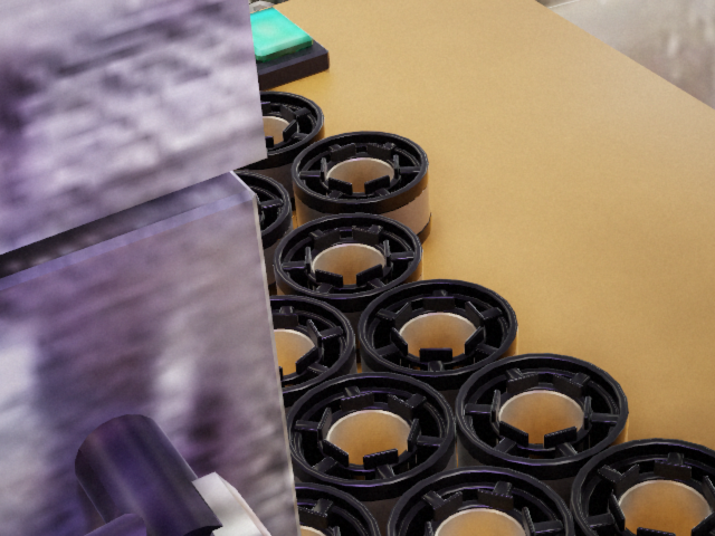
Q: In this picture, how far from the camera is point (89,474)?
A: Roughly 12.7 cm from the viewpoint.
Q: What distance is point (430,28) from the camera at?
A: 37.1 cm from the camera.
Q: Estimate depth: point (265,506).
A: About 14.3 cm from the camera.
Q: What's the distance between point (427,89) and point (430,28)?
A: The distance is about 2.9 cm.
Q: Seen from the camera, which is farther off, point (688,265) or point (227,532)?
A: That would be point (688,265).
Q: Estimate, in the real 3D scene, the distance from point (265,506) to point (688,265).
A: Estimated: 16.1 cm.
